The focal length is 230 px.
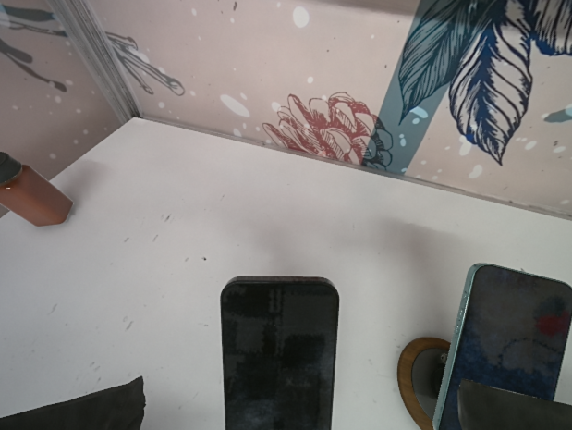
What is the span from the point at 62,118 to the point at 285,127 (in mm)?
427

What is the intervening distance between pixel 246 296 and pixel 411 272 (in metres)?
0.268

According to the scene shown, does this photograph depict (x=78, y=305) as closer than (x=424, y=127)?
Yes

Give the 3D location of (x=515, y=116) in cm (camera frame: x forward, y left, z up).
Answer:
(32.9, -34.6, 14.8)

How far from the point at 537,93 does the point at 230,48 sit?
46.3 cm

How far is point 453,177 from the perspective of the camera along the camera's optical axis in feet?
1.381

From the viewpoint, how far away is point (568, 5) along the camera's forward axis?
238 mm

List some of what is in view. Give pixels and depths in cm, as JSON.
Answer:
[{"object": "black phone", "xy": [292, 321], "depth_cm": 13.6}, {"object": "reddish-brown spice jar", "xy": [49, 200], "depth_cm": 32.8}]

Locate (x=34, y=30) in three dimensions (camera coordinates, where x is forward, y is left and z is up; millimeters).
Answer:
(380, 404, 298)

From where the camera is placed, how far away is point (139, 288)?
295mm

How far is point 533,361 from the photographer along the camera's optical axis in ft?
0.535

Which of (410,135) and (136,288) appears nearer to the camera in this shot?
(136,288)

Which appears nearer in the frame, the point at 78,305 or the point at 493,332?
the point at 493,332

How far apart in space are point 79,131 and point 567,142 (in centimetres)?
86.7

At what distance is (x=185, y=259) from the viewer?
1.044 feet

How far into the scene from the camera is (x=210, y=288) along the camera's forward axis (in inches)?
11.60

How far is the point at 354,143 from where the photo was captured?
0.439m

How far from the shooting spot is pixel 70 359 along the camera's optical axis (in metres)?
0.250
